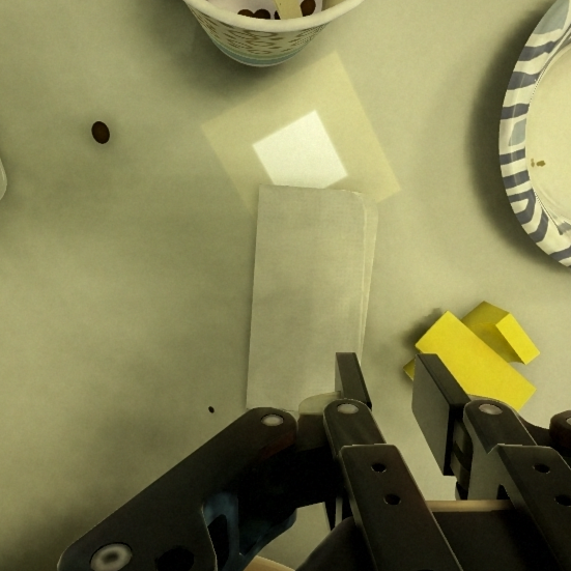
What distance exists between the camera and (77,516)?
0.293 metres

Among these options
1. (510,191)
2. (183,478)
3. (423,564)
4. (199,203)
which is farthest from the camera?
(199,203)

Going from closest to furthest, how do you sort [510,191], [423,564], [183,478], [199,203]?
[423,564], [183,478], [510,191], [199,203]

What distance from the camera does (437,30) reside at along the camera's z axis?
0.832ft

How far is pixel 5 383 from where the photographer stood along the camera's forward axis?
0.897ft

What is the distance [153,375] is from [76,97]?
149 millimetres

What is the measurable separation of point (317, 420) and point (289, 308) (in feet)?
0.488

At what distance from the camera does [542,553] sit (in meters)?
0.076

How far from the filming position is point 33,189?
0.254m

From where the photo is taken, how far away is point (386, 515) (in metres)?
0.078

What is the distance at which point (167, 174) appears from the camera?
0.845ft

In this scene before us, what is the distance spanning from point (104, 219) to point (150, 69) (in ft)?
0.256

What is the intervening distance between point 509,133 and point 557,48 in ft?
0.162

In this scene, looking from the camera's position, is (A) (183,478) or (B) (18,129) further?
(B) (18,129)

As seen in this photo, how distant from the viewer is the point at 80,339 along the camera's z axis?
27.1 centimetres

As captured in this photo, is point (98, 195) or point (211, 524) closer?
point (211, 524)

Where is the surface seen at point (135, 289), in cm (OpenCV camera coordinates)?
(-8.1, 0.2, 26.8)

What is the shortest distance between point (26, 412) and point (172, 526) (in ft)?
0.772

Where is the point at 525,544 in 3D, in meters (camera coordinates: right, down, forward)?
(0.040, 0.043, 0.081)

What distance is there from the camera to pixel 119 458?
28.7cm

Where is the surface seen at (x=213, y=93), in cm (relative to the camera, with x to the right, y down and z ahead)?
(-3.6, -9.6, 25.1)

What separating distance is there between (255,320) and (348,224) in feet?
0.240
